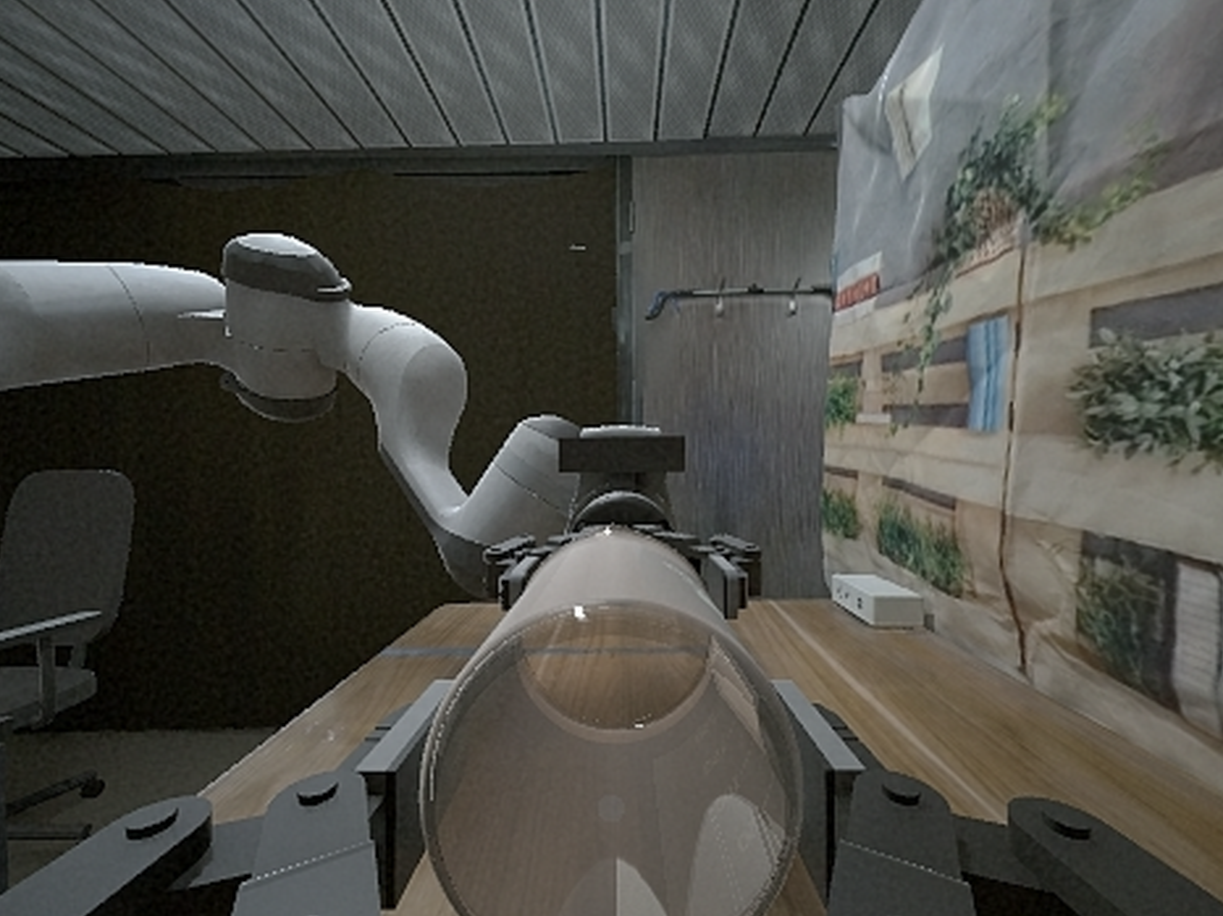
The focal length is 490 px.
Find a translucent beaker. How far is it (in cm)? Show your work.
Location: (583, 725)
Endpoints: (441, 885), (760, 672)
Size in the image = sqrt((760 - 441)**2 + (885 - 672)**2) = 384 px
Real size ~ 6.5 cm
Distance = focal length * real size / size in the image = 490 * 6.5 / 384 = 8.3 cm
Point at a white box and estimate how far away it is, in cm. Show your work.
Location: (893, 604)
Endpoints: (834, 602), (923, 602)
Size in the image = 923 - 834 = 89 px
Real size ~ 13.3 cm
Distance = focal length * real size / size in the image = 490 * 13.3 / 89 = 73.2 cm
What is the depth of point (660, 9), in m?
1.407
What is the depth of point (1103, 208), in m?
0.395
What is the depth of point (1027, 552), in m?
0.483
